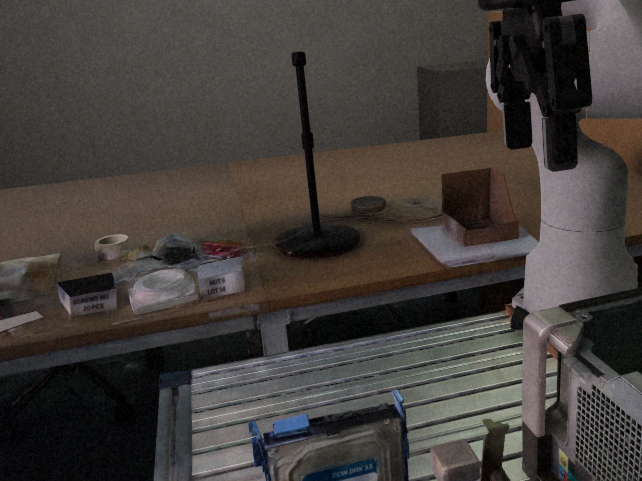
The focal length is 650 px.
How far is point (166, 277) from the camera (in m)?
1.309
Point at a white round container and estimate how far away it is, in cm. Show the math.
Position in the image: (175, 288)
Edge pixels: (129, 297), (194, 282)
Span in the image = sqrt((194 - 129)^2 + (297 - 282)^2) = 67 px
Real span: about 12.4 cm
Distance = focal length * real span / span in the image = 650 * 12.4 / 67 = 120.3 cm
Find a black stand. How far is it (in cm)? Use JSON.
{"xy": [300, 247], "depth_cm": 144.8}
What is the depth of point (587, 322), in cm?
61.7
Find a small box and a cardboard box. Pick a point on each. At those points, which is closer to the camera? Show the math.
Small box: pixel (232, 276), depth: about 127.3 cm
Cardboard box: pixel (465, 196), depth: about 154.1 cm
Compare the depths: 127.3 < 154.1
Closer: small box
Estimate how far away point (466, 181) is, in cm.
153.2
